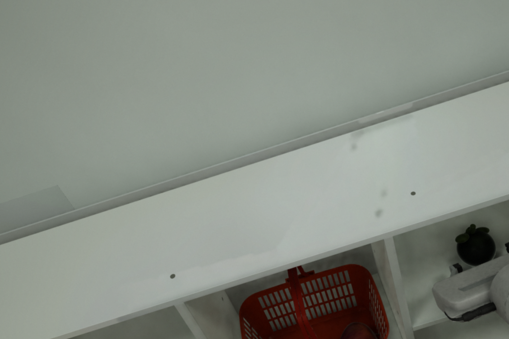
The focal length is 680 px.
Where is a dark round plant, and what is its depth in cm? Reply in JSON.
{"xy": [470, 249], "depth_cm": 102.4}
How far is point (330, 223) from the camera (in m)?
0.879
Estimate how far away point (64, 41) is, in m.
0.830
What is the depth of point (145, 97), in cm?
90.9
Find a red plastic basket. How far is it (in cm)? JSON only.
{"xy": [334, 323], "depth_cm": 117.8}
